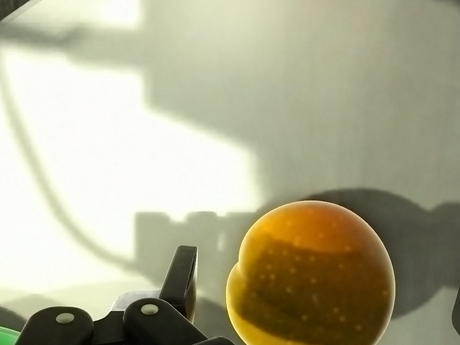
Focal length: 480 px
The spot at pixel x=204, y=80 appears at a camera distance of 17.5 centimeters.
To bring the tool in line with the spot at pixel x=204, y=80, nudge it left.
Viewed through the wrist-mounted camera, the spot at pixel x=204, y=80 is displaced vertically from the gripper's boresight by 5.9 centimeters up.
